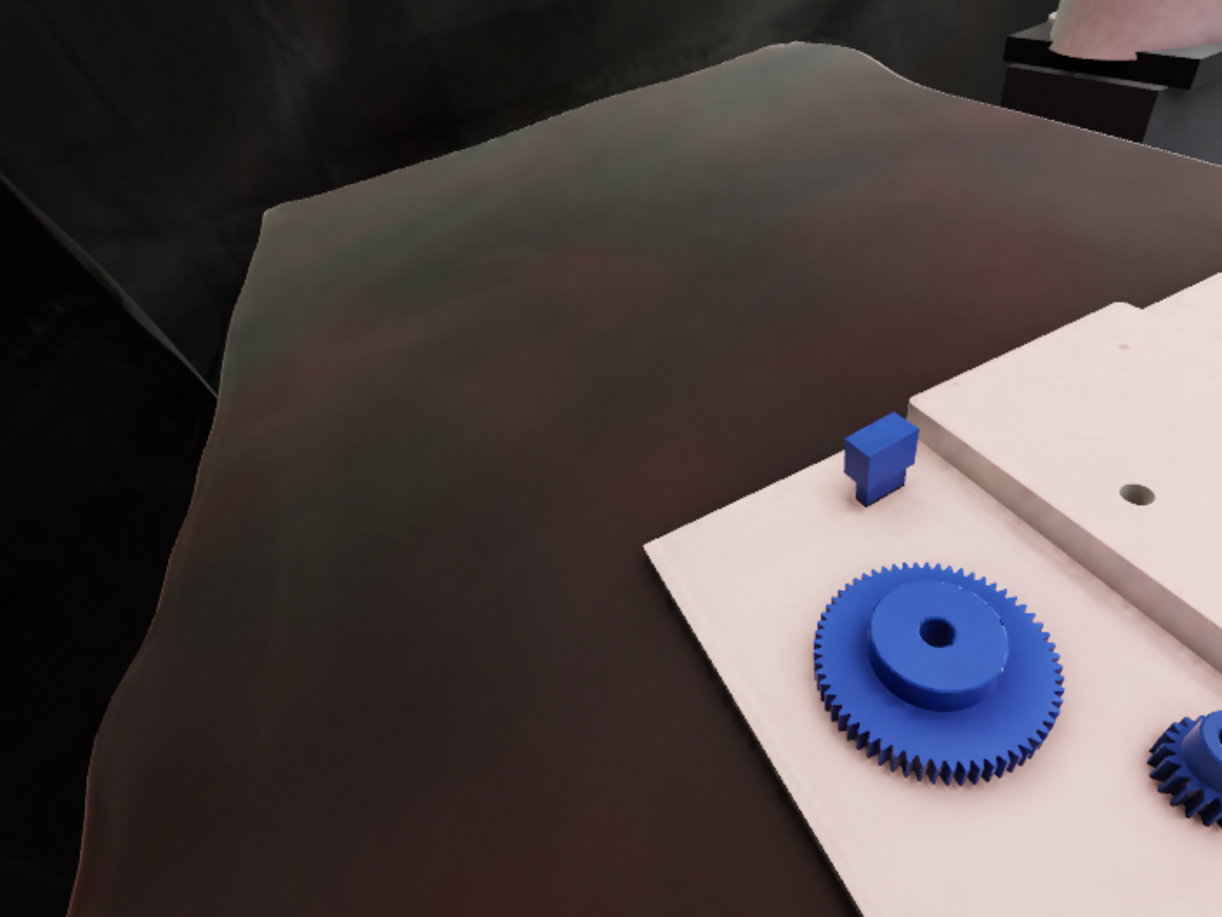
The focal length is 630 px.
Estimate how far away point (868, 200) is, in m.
0.407
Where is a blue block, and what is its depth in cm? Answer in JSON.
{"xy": [880, 457], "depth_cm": 20.4}
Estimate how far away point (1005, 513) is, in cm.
20.9
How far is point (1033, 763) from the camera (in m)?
0.155
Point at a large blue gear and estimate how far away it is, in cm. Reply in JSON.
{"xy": [971, 662], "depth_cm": 15.4}
